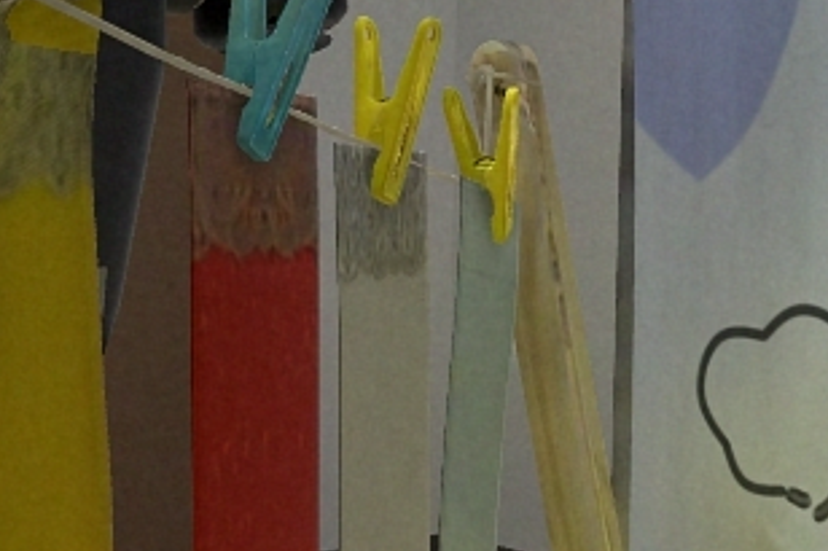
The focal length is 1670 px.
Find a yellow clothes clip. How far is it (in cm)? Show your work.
Location: (404, 114)
Opposite edges: (354, 110), (422, 110)
Apparent size = 422 − 354 = 68 px
Real size ≈ 2.1 cm
Distance from the camera = focal length × real size ÷ apparent size = 1670 × 2.1 ÷ 68 = 51.6 cm
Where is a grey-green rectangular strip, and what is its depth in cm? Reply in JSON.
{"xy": [458, 533], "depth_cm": 59.2}
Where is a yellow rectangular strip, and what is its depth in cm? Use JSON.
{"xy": [28, 493], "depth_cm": 37.6}
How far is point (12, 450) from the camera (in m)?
0.370
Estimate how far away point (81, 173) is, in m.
0.395
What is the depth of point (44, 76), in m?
0.378
